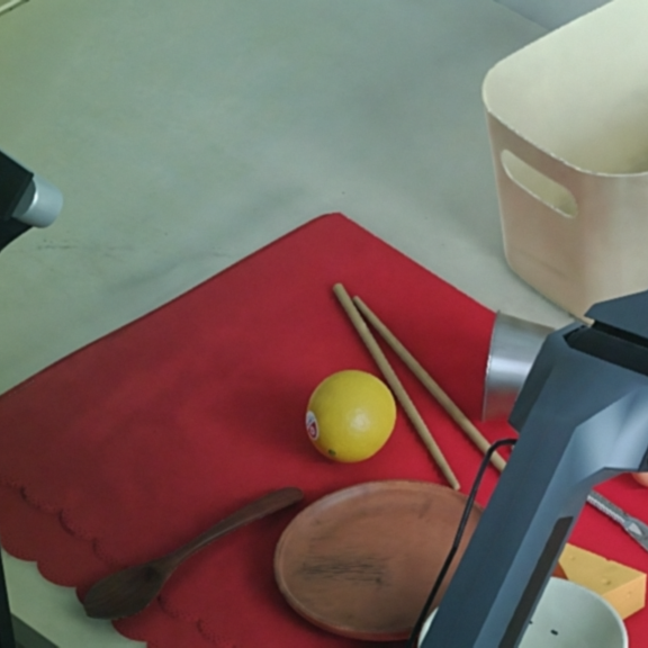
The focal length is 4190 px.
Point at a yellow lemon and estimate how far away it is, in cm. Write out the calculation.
Position in the image: (358, 426)
Opposite edges: (317, 448), (382, 383)
Size in the image = √((382 − 317)² + (448 − 383)²) = 92 px
True size ≈ 6.1 cm
Distance from the camera = focal length × true size / size in the image = 4190 × 6.1 / 92 = 277.8 cm
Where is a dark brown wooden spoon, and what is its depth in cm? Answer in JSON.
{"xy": [144, 585], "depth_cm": 270.1}
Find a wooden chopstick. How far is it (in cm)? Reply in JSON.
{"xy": [416, 421], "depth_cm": 282.1}
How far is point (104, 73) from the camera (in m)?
3.176
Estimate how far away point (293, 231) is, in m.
3.009
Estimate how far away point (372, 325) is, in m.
2.917
